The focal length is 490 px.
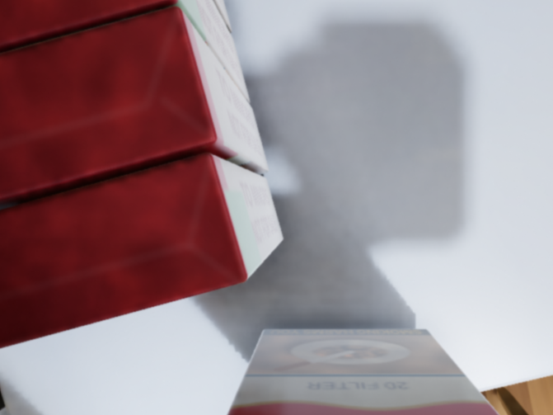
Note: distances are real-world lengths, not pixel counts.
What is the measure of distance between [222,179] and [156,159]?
1.1 centimetres

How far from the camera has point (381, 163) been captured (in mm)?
167

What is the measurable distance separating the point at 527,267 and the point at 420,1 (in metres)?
0.097

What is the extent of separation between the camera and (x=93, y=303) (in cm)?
8.5

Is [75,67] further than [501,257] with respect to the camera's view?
No

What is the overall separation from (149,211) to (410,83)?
0.113m

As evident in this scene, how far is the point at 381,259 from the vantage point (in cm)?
16.8

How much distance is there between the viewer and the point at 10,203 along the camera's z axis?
93 mm

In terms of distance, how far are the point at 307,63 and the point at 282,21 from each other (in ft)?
0.053

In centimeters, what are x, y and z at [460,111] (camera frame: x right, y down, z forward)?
(6.2, -3.2, 16.5)

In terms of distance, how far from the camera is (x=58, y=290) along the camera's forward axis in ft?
0.282

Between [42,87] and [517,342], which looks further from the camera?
[517,342]

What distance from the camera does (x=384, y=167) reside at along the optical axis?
0.548 feet

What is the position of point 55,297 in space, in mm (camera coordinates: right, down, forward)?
(-37, 15, 86)

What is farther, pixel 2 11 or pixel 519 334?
pixel 519 334

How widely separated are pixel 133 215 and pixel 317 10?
0.113m

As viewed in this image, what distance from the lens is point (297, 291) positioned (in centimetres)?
17.0

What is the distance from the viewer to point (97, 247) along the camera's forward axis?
85 millimetres

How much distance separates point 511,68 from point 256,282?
11.2 centimetres

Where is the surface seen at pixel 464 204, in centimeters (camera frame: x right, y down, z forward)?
(6.5, -0.1, 16.5)

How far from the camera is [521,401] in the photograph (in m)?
1.032
